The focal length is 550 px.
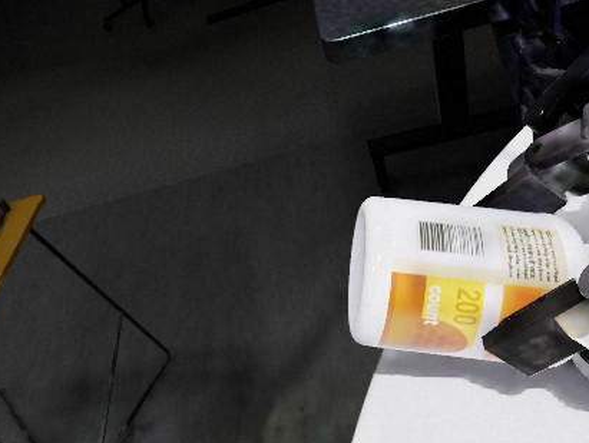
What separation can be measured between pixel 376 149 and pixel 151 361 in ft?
2.92

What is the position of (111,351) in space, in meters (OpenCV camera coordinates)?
(-0.556, 0.381, 1.652)

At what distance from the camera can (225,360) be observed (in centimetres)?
153.2

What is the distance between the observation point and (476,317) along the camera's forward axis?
19.0 cm

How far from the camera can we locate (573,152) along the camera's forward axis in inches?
7.95

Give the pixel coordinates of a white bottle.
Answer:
[496, 257]

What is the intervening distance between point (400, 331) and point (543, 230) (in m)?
0.06

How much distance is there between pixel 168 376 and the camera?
5.070 ft

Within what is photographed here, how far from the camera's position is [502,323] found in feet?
0.62

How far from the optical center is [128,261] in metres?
1.89

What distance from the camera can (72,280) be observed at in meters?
1.90

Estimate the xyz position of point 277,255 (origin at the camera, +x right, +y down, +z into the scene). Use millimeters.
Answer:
(-62, 98, 1734)

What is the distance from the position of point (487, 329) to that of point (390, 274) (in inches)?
1.45

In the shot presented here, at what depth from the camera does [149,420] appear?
1.47 m
